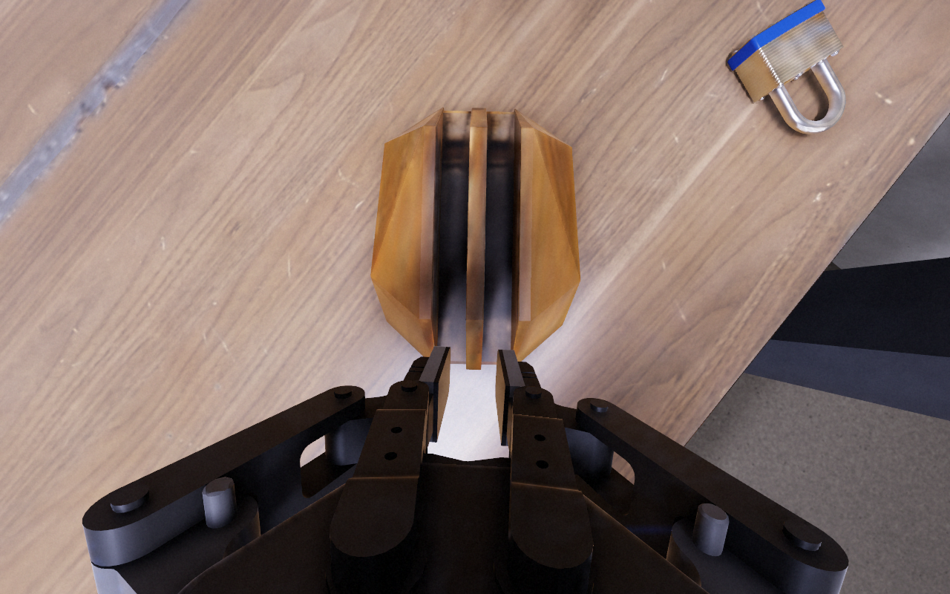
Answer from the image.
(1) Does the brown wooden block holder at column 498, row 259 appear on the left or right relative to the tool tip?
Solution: Right.
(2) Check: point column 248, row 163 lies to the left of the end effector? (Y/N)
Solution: Y.
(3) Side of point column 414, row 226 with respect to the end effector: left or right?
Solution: Left.
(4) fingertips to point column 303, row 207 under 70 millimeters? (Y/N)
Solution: N.
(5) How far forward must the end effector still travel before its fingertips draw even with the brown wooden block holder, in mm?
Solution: 101 millimeters.
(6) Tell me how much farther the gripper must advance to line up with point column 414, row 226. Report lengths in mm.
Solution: 69 millimeters.
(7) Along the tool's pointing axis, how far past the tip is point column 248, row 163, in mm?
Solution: 124 millimeters.
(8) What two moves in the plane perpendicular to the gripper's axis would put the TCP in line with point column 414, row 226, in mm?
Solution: Left by 34 millimeters, then up by 59 millimeters.
